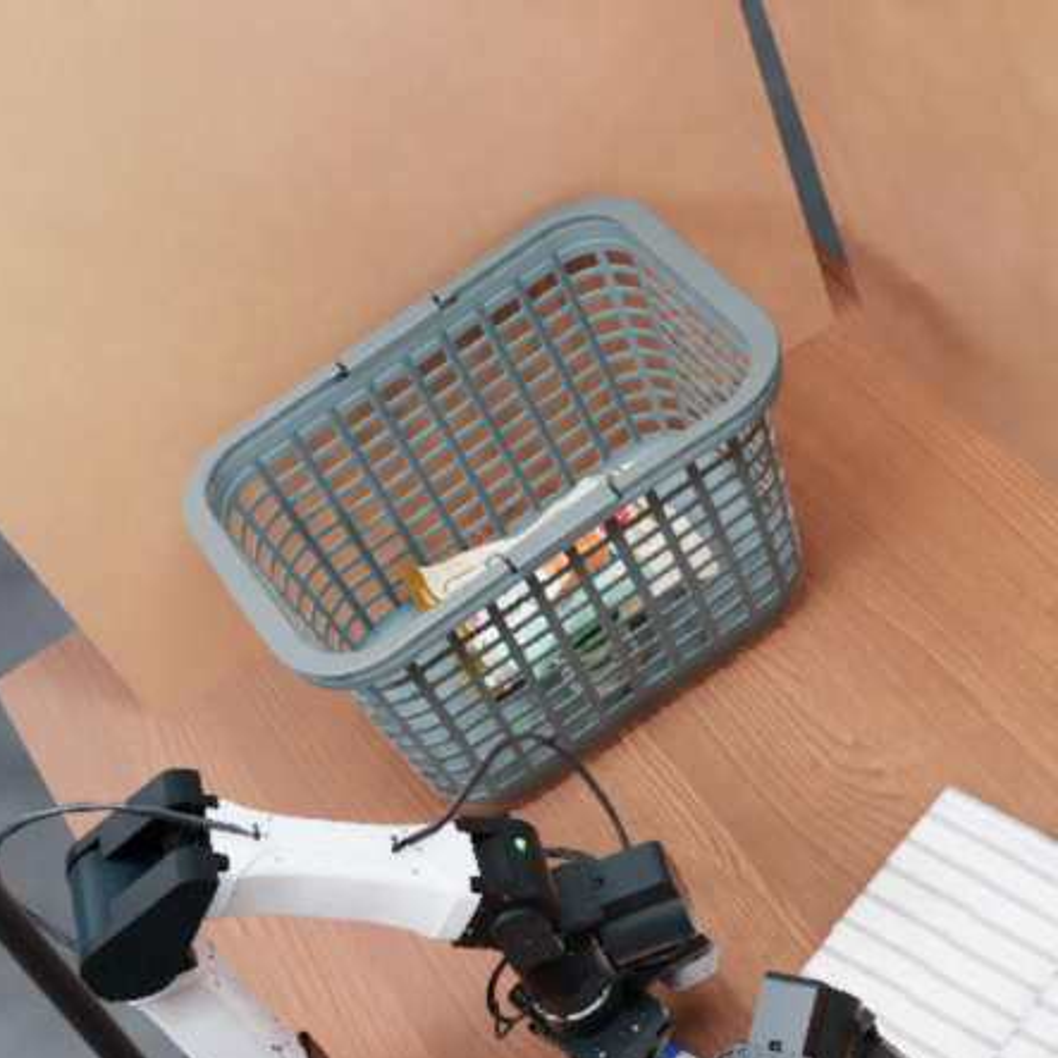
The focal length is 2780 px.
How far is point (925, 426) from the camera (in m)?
2.27
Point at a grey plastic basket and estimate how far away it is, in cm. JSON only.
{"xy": [698, 490], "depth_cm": 203.9}
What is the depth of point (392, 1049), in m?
2.10
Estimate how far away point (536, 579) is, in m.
2.02
